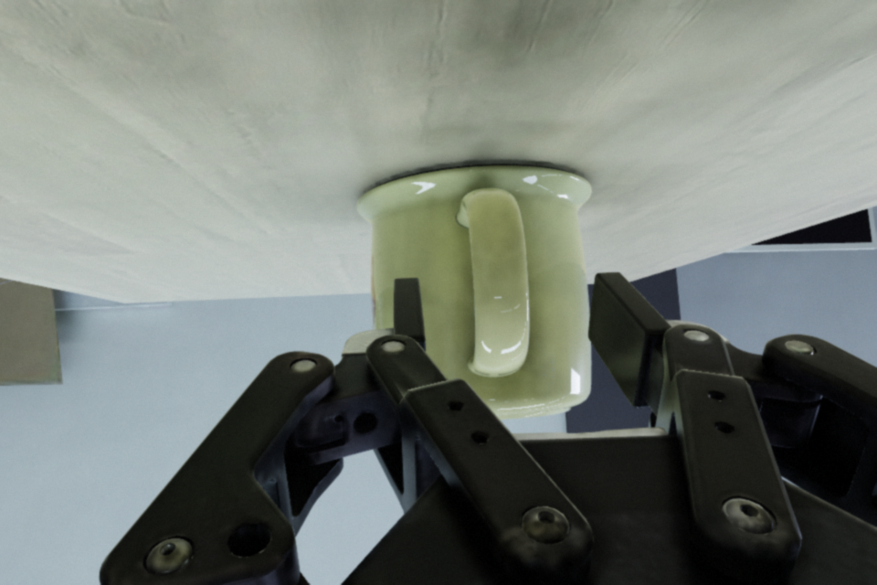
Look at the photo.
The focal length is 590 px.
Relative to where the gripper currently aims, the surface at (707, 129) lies 65mm to the right and 45mm up.
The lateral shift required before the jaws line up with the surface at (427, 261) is 21mm to the left.
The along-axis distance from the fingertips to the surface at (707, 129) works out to 28mm.
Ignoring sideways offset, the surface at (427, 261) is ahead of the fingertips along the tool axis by 36mm.
